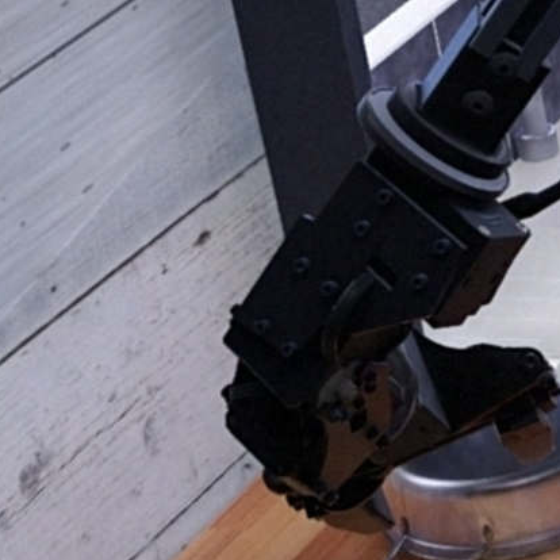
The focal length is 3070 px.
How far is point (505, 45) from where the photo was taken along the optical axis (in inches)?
34.01

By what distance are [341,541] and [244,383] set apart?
8.69 inches

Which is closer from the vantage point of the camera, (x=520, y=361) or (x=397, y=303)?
(x=397, y=303)

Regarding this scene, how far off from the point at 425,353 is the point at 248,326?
0.414 feet

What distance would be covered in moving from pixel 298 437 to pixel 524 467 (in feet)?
0.658

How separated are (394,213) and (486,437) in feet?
0.939

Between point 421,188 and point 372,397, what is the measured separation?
0.266 feet

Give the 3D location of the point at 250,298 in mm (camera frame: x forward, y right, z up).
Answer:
(906, -9, -5)

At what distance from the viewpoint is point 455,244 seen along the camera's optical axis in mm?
867

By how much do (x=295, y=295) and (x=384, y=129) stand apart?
60mm

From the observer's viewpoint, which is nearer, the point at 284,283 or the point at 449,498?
the point at 284,283

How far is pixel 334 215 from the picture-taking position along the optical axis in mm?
888

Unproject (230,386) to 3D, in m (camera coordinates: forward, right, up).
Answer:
(0.960, -0.015, -0.033)

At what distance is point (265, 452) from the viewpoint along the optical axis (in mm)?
941

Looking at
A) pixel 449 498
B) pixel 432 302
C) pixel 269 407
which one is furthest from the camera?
pixel 449 498

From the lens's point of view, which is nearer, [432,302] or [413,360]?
[432,302]

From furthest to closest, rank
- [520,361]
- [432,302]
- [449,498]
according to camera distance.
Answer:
[449,498]
[520,361]
[432,302]

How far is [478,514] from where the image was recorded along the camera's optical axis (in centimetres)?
111.9

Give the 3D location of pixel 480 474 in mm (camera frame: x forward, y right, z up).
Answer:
(1123, 73, -71)

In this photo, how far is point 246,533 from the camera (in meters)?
1.187

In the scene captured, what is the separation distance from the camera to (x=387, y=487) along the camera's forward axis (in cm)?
114.8

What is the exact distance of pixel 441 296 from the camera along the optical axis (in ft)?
2.862

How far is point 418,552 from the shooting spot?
1138 mm
